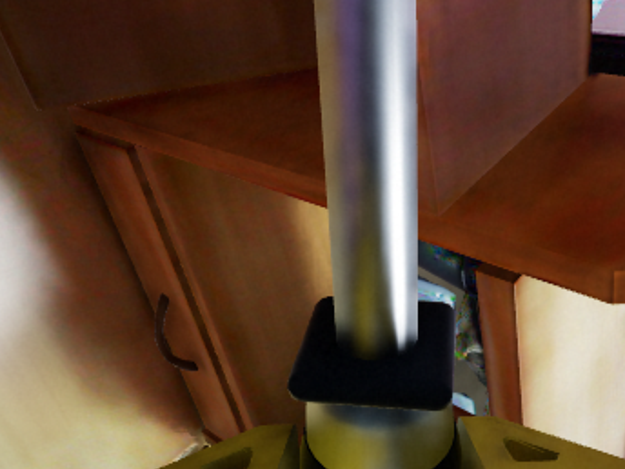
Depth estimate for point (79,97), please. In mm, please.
384 millimetres
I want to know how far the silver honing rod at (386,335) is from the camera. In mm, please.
78 millimetres
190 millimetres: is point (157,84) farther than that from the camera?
Yes
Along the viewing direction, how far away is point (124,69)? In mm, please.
372 millimetres
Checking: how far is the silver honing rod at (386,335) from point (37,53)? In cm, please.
34.8 centimetres
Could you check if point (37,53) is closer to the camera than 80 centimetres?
Yes
